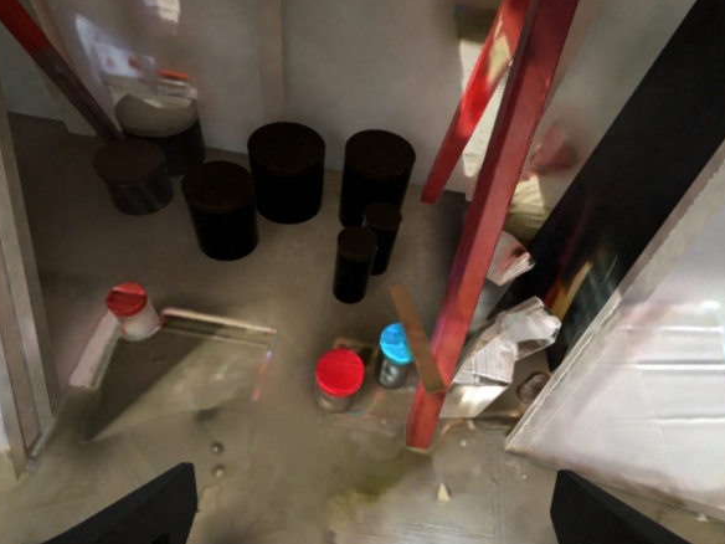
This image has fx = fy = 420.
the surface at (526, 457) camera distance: 86 cm
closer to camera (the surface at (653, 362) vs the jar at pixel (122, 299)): the surface at (653, 362)
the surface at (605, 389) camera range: 71 cm
